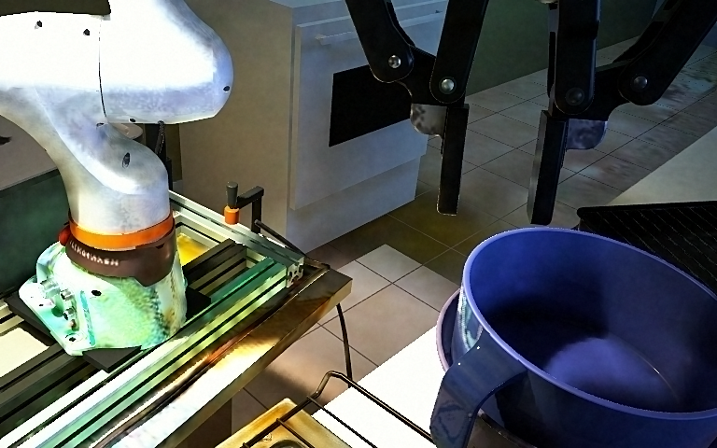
> Pick the farther one: the point at <601, 257> or the point at <266, 326>.
the point at <266, 326>
> From the camera, how far is the point at <505, 308>?
approximately 30.2 centimeters
> I'd like the distance from the camera to the point at <434, 132>.
approximately 22.4 centimeters
> Measure how far the point at <63, 259> and the point at <601, 257> are from each other.
approximately 69.0 centimeters
